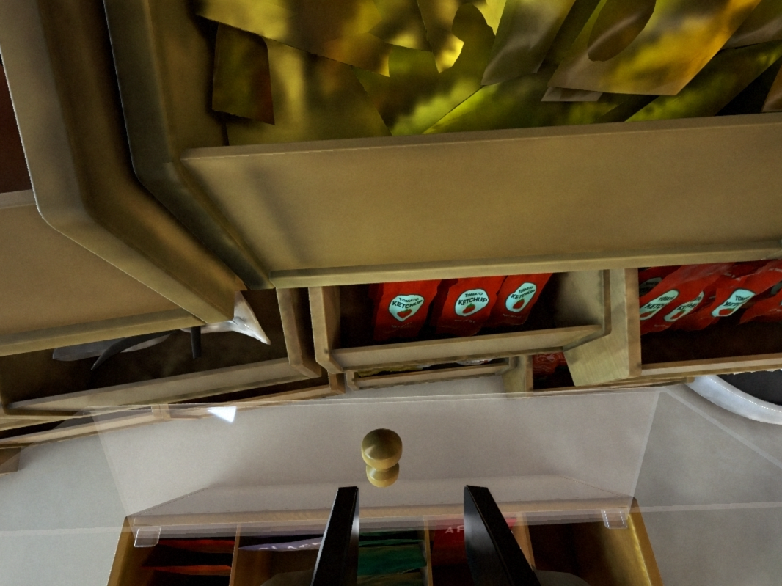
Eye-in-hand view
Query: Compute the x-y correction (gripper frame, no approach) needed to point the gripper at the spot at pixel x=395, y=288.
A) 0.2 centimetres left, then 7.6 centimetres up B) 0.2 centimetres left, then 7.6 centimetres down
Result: A
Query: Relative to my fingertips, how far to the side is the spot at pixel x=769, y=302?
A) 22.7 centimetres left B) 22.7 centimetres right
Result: B
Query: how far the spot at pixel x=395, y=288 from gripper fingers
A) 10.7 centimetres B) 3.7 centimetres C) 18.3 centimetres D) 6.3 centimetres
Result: A
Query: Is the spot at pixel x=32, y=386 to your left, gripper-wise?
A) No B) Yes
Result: B
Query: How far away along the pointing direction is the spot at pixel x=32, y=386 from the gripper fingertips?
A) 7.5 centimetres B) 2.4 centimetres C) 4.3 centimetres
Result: A
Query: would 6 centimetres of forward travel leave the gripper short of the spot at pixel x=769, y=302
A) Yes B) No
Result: A
